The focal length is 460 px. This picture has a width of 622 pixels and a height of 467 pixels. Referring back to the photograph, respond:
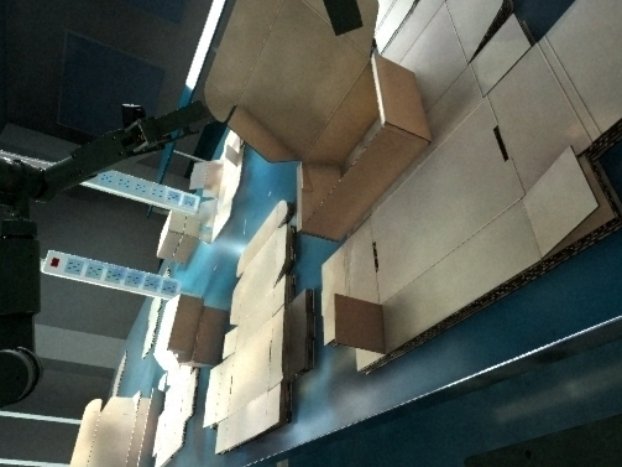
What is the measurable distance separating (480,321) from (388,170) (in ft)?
0.61

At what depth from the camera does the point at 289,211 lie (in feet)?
2.56

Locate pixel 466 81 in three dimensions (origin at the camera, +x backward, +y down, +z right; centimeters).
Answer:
(-42.2, -13.7, 14.0)

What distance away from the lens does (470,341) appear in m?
0.35

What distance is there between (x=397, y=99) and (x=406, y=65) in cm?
10.3

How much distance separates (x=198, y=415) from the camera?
3.263 feet

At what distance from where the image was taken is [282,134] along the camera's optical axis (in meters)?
0.61

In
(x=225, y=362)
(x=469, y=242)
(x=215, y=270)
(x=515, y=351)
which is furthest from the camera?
(x=215, y=270)

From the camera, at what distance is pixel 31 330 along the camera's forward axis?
67.6 centimetres

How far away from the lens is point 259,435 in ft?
2.10

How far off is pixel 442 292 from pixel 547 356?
90 mm

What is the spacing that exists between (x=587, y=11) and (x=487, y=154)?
0.11 metres

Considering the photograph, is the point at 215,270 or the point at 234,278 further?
the point at 215,270

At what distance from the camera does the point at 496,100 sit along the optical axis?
0.38 meters

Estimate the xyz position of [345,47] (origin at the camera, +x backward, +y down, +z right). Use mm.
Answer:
(-504, -200, 37)

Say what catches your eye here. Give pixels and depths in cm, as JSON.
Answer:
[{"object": "flat brown cardboard blank", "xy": [434, 271], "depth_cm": 38.9}]

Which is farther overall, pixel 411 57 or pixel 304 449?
pixel 304 449

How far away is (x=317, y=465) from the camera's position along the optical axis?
6.393 feet
